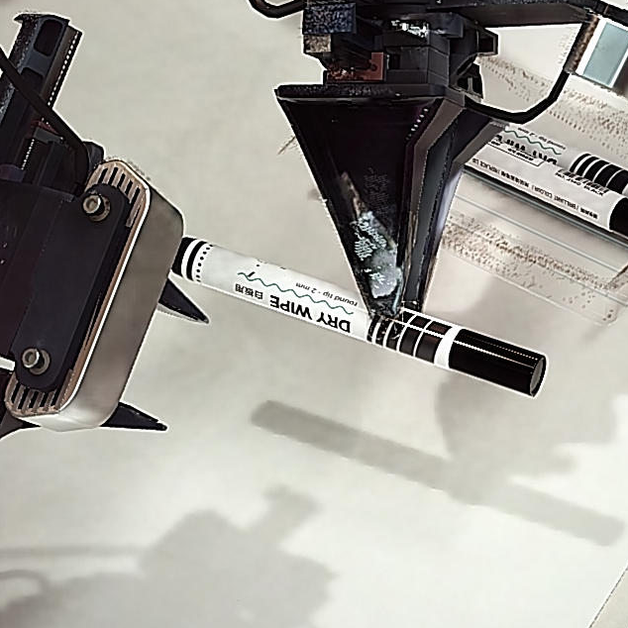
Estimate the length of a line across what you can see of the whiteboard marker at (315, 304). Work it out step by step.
True size ≈ 1.5 cm
Opposite edges: (310, 321), (324, 281)
Size in pixels = √((324 - 310)² + (321 - 281)²) = 42 px
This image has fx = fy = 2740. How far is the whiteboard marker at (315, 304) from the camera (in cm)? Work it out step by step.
Depth = focal length · true size / size in pixels = 2740 · 1.5 / 42 = 97.9 cm
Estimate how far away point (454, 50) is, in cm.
96.2
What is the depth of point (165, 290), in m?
0.88
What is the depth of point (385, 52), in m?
0.94
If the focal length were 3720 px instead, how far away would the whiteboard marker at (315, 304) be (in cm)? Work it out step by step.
Depth = focal length · true size / size in pixels = 3720 · 1.5 / 42 = 132.9 cm
